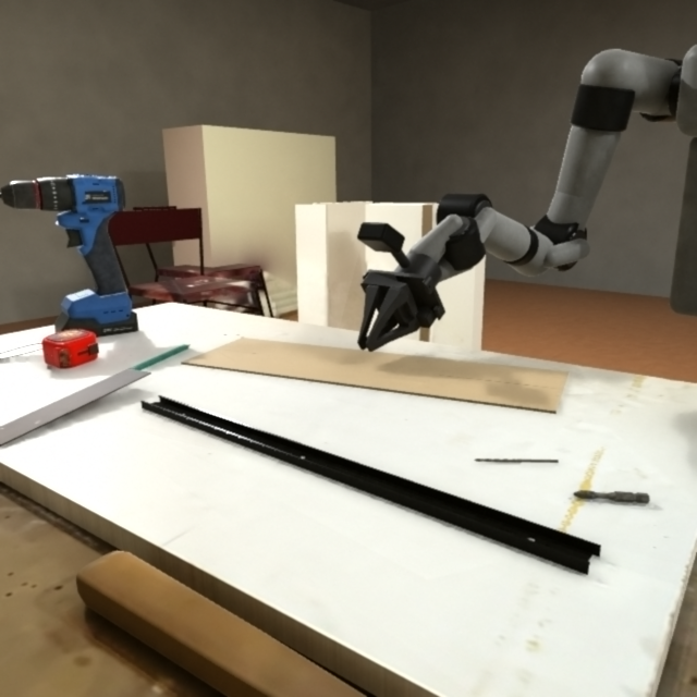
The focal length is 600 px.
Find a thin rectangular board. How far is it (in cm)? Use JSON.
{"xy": [376, 376], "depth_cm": 69.1}
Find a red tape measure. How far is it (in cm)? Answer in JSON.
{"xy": [83, 343], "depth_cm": 75.9}
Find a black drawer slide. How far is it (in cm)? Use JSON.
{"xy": [339, 469], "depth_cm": 46.4}
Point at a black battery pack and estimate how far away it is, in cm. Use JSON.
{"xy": [63, 319], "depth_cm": 90.0}
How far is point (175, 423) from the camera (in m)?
0.57
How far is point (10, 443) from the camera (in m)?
0.53
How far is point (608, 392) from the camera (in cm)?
63.5
